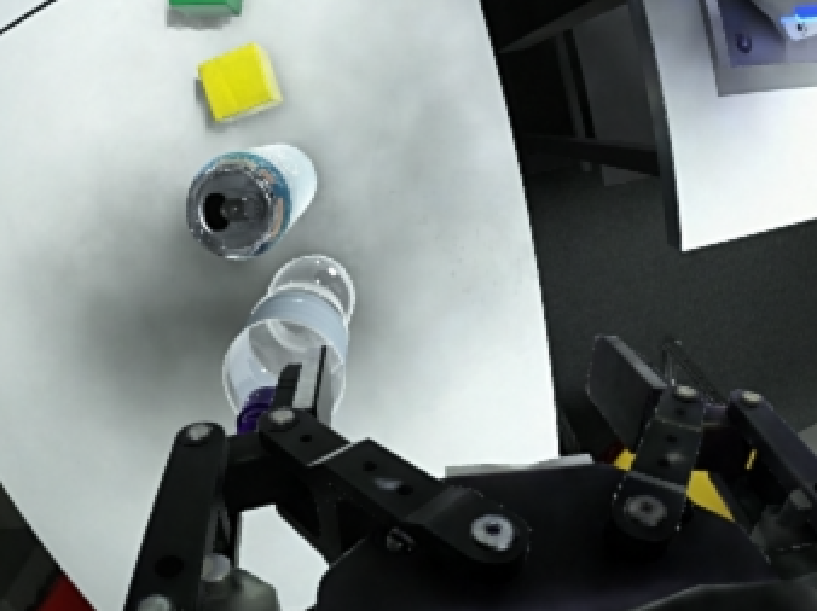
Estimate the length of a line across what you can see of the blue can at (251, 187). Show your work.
Actual size ≈ 6.3 cm
Edges: (251, 149), (251, 258)
Apparent size = 258 − 149 = 109 px
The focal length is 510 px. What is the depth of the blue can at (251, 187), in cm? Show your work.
Distance = focal length × actual size / apparent size = 510 × 6.3 / 109 = 29.5 cm
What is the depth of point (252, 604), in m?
0.069
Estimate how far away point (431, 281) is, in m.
0.465
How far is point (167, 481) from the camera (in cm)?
8.7
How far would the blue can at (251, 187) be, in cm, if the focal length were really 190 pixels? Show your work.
Distance = focal length × actual size / apparent size = 190 × 6.3 / 109 = 11.0 cm
